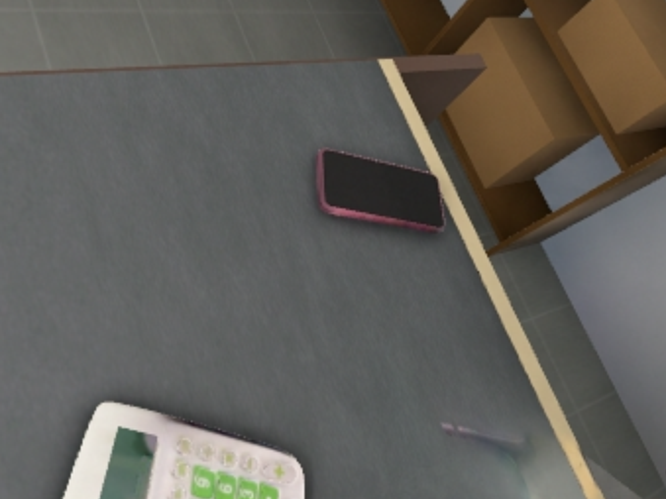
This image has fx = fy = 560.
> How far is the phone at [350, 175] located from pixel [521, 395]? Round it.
29 centimeters
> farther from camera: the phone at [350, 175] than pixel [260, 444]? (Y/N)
Y
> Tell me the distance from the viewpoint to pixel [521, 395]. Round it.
60 centimeters
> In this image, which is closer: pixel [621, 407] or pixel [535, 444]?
pixel [535, 444]
